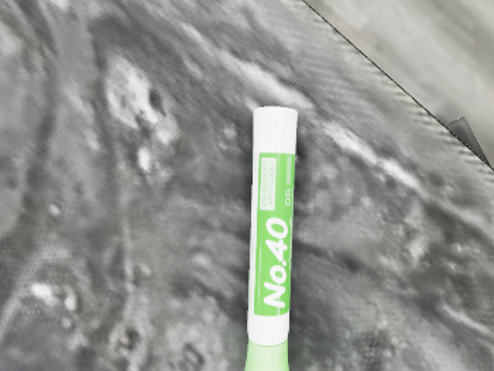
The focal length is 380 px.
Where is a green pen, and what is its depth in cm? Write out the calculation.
Location: (278, 246)
Edge pixels: (268, 345), (276, 107)
Apparent span = √((276 - 268)² + (345 - 107)²) = 238 px
Physical span ≈ 9.2 cm
Distance from the camera = focal length · physical span / apparent span = 380 · 9.2 / 238 = 14.7 cm
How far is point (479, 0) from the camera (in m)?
1.179
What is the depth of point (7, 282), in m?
0.163
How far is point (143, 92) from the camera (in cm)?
16.9
